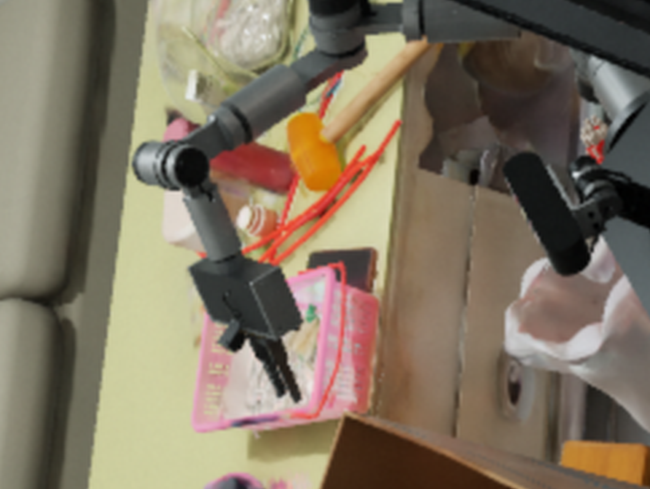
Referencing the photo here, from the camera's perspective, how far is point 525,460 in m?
2.69

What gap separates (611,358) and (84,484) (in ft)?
5.50

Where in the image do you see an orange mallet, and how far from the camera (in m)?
[302, 143], 3.306 m

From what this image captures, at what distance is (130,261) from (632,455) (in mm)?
1125

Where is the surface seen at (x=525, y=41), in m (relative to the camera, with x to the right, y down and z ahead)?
(0.317, -0.321, 3.502)

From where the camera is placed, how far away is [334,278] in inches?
121.37

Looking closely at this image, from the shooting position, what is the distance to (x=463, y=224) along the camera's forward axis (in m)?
3.31

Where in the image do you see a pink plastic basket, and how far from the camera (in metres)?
[350, 315], 3.105 metres

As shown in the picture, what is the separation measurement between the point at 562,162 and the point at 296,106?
913 millimetres

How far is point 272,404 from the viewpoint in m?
3.27

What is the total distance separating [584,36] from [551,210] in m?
0.26

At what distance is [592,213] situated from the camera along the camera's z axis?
2254 millimetres

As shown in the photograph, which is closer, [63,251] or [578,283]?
[578,283]

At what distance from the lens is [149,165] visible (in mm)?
2578

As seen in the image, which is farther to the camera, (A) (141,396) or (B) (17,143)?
(B) (17,143)

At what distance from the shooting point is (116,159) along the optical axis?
4.54 metres

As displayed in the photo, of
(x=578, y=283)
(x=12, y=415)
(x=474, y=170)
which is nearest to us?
(x=578, y=283)

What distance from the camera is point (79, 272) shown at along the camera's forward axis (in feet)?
14.58

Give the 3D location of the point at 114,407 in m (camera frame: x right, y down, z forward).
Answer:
(-0.359, 0.276, 3.719)
